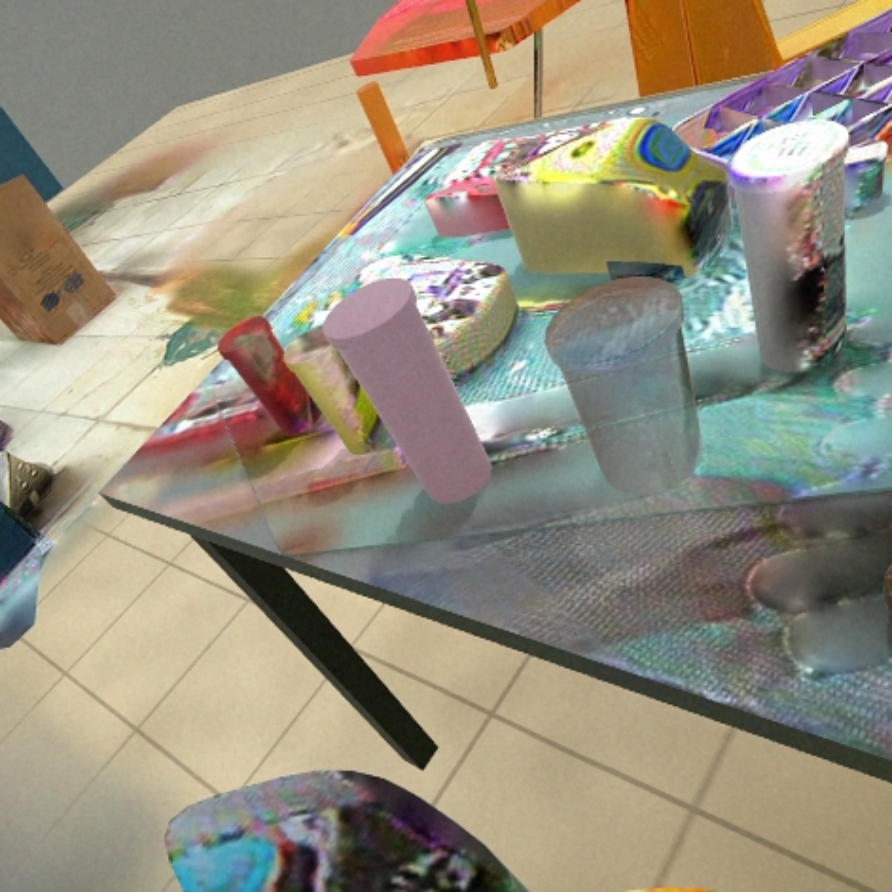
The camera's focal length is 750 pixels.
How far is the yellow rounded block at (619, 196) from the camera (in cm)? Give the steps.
Physical size ≈ 16.9 cm
Edge pixels: (498, 196), (729, 196)
Size in the image = 729 - 498 = 231 px
Distance from the camera = focal length × physical size / size in the image = 750 × 16.9 / 231 = 54.9 cm
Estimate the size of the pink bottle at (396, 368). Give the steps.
Physical size ≈ 13.9 cm
Edge pixels: (357, 289), (462, 499)
Size in the image = √((462 - 357)² + (499 - 289)²) = 235 px
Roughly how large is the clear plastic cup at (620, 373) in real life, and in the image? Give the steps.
Physical size ≈ 11.2 cm
Edge pixels: (607, 282), (637, 493)
Size in the image = √((637 - 607)² + (493 - 282)²) = 213 px
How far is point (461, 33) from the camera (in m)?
1.241
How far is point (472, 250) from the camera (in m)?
0.700
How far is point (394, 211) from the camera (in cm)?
84.3
